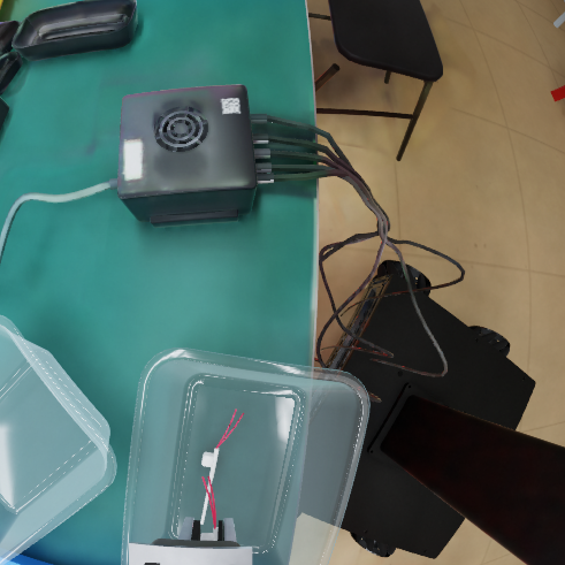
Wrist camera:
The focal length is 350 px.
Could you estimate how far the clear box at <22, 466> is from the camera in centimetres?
approximately 18.2 cm
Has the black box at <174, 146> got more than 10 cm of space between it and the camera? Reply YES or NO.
YES
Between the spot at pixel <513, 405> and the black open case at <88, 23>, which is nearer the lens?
the black open case at <88, 23>
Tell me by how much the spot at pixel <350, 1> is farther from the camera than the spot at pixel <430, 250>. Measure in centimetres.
approximately 21.7 cm
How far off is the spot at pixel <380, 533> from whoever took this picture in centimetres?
approximately 67.5 cm
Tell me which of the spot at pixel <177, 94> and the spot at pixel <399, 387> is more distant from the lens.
the spot at pixel <399, 387>
